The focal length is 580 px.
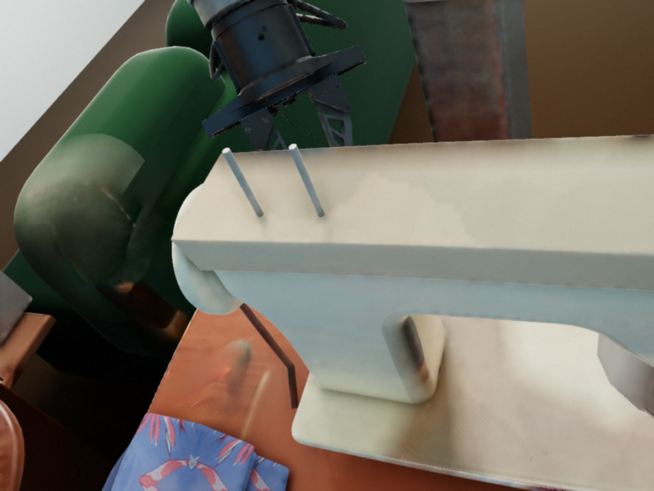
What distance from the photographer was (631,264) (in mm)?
274

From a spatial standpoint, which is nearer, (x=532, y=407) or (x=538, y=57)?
(x=532, y=407)

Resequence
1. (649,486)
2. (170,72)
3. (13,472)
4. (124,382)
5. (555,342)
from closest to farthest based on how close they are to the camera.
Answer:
(649,486) → (555,342) → (13,472) → (170,72) → (124,382)

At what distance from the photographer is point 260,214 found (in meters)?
0.37

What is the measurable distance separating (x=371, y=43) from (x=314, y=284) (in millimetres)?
1509

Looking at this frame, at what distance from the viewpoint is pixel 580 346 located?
461 mm

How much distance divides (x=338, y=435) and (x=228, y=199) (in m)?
0.22

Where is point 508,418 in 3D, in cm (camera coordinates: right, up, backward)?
(13.9, -13.2, -44.1)

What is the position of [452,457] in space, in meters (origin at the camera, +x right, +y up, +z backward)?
(0.095, -0.160, -0.435)

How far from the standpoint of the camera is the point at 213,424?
0.59 meters

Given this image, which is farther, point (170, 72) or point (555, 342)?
point (170, 72)

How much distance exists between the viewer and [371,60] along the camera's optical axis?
5.726 ft

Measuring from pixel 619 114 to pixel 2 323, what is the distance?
166.9 cm

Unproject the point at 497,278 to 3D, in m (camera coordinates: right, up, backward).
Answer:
(0.092, -0.018, -0.313)

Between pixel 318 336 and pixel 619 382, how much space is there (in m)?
0.23

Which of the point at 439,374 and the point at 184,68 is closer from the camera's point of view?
the point at 439,374

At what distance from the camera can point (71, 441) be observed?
1121 millimetres

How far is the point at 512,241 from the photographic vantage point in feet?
0.97

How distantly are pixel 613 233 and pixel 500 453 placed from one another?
0.22 m

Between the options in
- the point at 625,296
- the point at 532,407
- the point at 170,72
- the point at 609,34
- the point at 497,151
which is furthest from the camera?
the point at 609,34

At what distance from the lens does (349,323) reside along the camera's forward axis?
0.40m

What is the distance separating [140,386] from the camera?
1571mm
